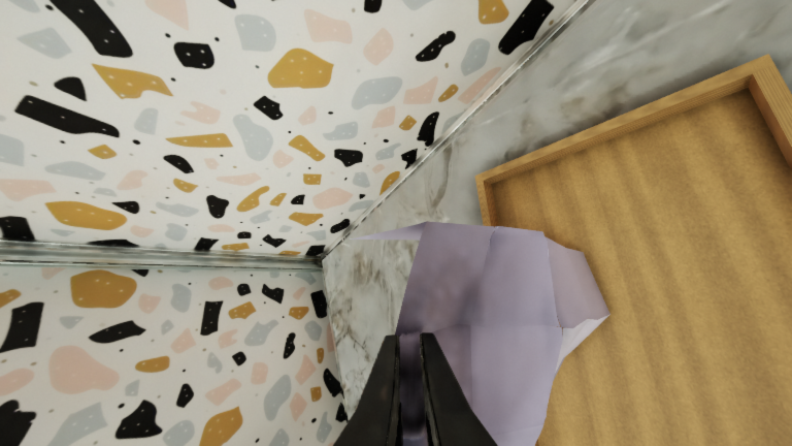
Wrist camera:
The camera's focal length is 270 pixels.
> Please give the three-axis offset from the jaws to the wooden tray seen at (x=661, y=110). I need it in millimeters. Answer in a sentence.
To touch the wooden tray seen at (x=661, y=110), the robot must shift its gripper 176 millimetres to the right, 65 millimetres up and 138 millimetres forward.
